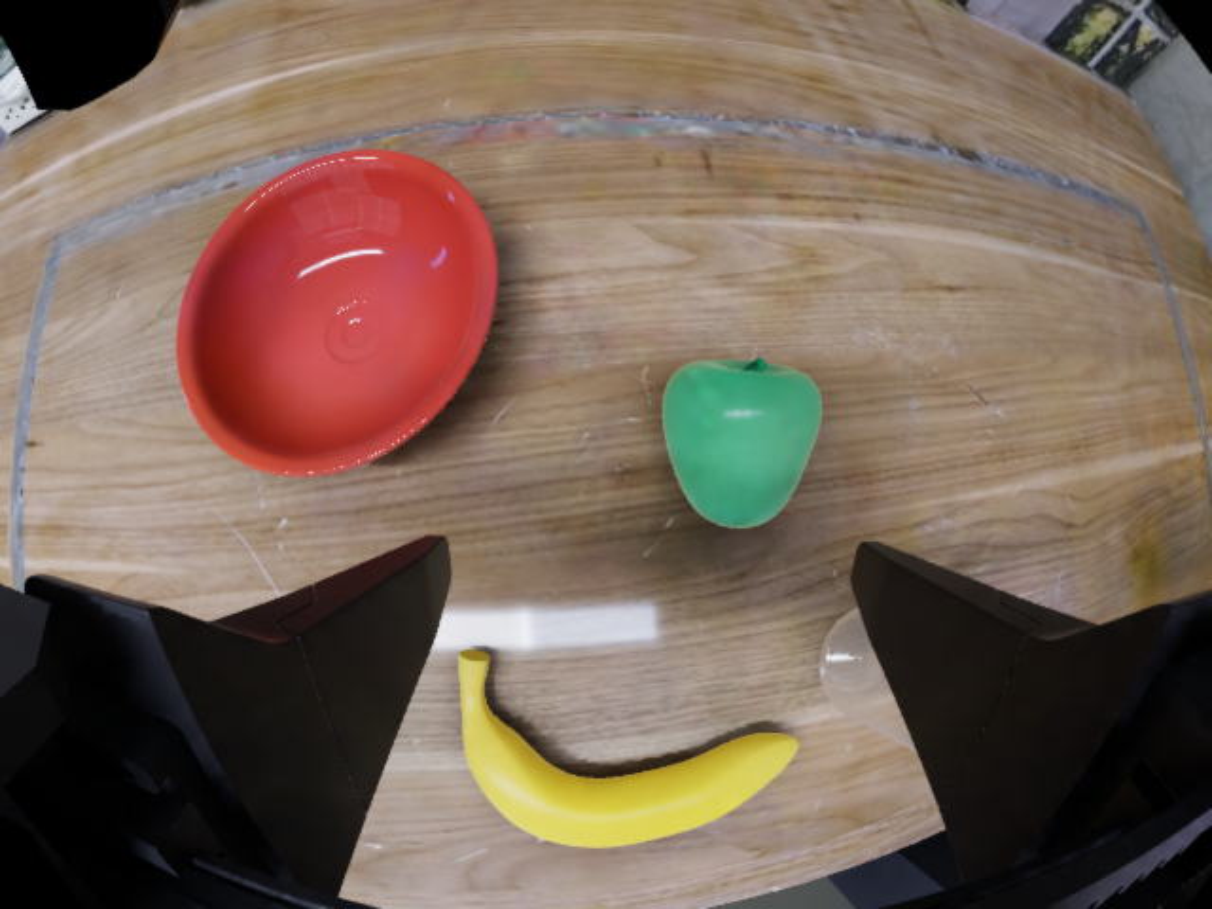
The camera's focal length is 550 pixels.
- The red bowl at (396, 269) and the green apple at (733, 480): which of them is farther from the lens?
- Depth comparison of the red bowl at (396, 269) and the green apple at (733, 480): the farther is the red bowl.
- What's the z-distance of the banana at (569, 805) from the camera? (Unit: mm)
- The banana at (569, 805) has a depth from the camera of 207 mm.
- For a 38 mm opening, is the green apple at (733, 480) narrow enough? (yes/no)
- no
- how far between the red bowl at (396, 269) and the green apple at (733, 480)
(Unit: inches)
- A string stretched from the red bowl at (396, 269) to the green apple at (733, 480) would measure 7.8 in.
